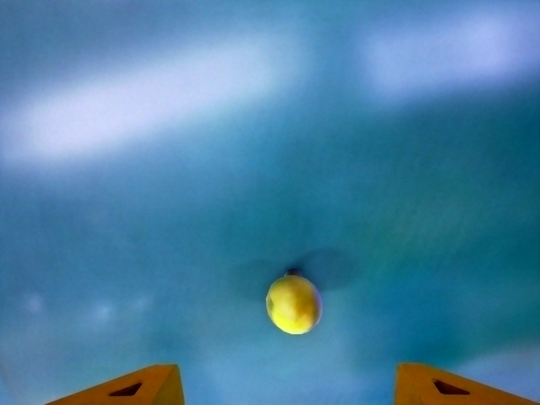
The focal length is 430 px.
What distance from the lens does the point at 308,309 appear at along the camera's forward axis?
150 millimetres

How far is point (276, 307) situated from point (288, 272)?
28 millimetres

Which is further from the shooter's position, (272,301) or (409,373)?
(272,301)

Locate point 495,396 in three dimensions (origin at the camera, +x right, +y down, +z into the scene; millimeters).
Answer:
(36, 31, 69)

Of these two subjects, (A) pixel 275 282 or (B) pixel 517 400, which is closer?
(B) pixel 517 400

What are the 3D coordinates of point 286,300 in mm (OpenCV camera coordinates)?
(6, 34, 150)

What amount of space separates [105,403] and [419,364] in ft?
0.184

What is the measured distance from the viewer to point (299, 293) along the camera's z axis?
152 mm

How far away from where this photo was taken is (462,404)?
67 mm

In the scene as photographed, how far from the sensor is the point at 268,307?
15.6 centimetres

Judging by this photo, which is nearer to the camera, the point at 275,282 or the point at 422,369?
the point at 422,369

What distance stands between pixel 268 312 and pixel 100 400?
3.55 inches

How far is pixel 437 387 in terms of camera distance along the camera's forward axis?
76mm

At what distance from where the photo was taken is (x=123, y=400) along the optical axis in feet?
0.231

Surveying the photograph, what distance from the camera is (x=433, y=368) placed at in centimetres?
8.0

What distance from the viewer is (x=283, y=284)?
0.156 meters

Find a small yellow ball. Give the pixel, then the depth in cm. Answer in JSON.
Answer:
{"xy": [298, 299], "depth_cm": 15.0}

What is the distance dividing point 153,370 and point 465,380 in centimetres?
5.6
